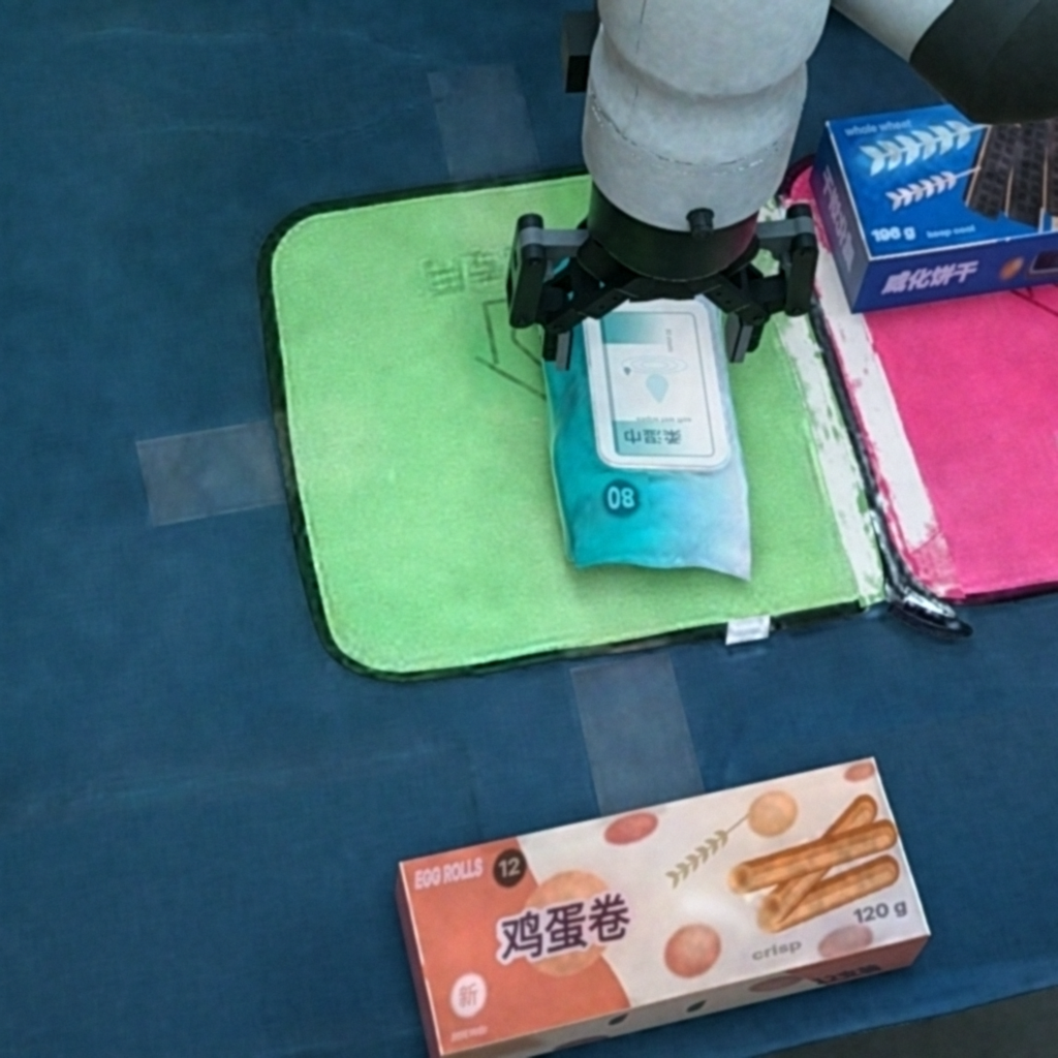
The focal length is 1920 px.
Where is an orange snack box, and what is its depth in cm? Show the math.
Pixel: (596, 925)
Edge pixels: (411, 971), (907, 861)
Apparent size = sqrt((907 - 411)**2 + (971 - 861)**2) = 508 px
Real size ~ 22.9 cm
Depth = focal length * real size / apparent size = 1920 * 22.9 / 508 = 86.6 cm
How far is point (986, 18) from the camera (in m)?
0.703
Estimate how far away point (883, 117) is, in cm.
105.8
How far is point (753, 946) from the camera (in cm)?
85.1
